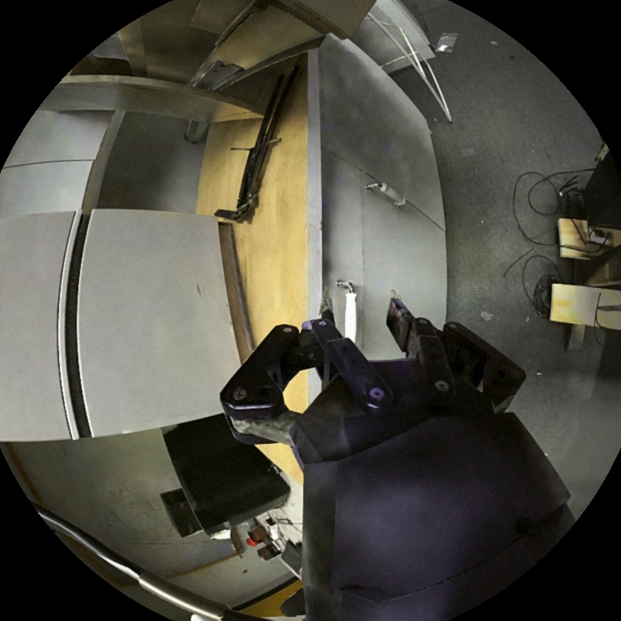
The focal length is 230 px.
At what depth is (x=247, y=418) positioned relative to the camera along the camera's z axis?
0.08 meters

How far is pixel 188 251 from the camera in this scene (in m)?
0.38

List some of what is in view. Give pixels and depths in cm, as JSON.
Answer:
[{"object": "small tripod", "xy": [255, 159], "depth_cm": 36.4}]

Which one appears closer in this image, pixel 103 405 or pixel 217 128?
pixel 103 405

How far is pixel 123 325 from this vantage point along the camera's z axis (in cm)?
26.9

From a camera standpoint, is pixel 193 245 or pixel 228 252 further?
pixel 228 252

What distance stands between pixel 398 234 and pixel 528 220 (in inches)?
28.07

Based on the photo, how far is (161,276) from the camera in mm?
330

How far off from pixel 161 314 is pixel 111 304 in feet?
0.28

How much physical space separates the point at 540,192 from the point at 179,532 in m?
2.23

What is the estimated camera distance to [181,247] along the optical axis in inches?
14.49

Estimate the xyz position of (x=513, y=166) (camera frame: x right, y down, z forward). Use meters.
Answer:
(0.883, -0.626, 0.605)

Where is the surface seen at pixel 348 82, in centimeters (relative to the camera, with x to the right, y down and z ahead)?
(9.4, -56.8, 38.1)

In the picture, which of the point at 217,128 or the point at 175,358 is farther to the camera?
the point at 217,128

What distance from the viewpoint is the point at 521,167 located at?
57.4 centimetres

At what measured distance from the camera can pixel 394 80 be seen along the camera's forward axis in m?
0.91

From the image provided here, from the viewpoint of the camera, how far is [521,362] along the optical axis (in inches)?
26.70

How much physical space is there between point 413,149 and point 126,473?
6.449ft
